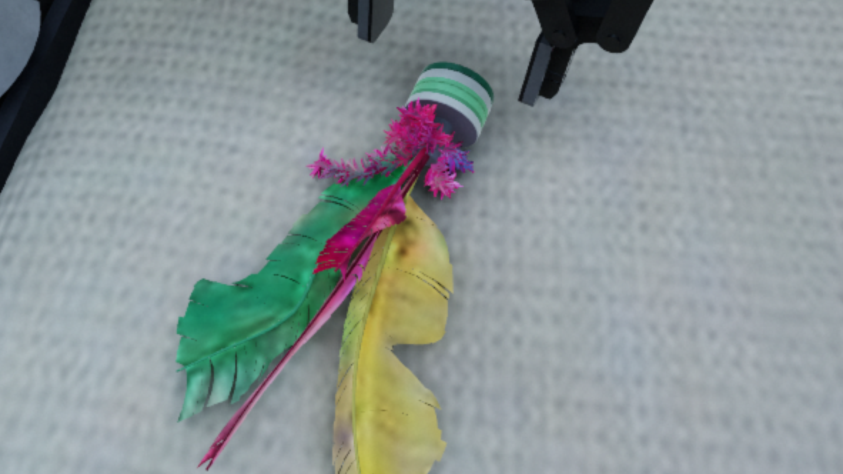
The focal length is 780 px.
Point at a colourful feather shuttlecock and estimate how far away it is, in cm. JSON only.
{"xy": [457, 96], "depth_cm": 34.3}
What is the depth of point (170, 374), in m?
0.318
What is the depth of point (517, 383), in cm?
31.3
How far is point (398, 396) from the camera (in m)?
0.304
